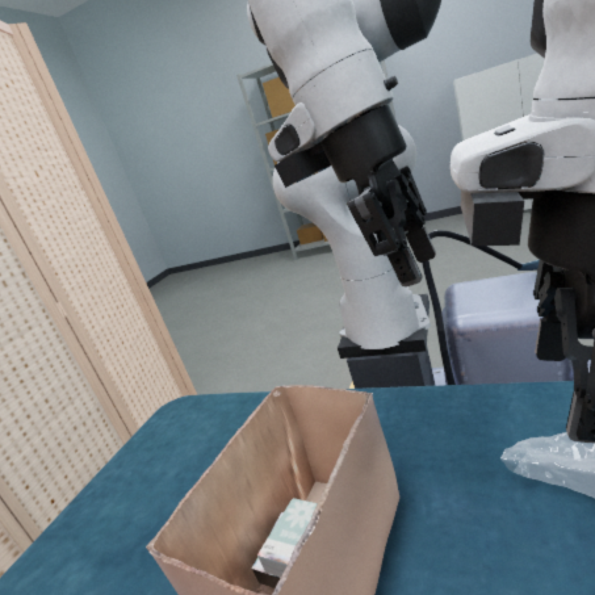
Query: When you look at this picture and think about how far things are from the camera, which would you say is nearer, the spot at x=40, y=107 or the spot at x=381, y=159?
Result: spot at x=381, y=159
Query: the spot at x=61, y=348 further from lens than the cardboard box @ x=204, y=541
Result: Yes
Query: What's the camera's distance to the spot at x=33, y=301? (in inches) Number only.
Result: 45
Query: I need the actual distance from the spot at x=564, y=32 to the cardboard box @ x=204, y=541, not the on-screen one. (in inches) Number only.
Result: 18
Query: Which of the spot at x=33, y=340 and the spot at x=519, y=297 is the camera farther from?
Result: spot at x=33, y=340
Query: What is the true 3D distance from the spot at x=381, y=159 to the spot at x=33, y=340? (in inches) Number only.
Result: 44
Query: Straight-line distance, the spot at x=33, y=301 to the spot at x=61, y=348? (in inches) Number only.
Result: 6
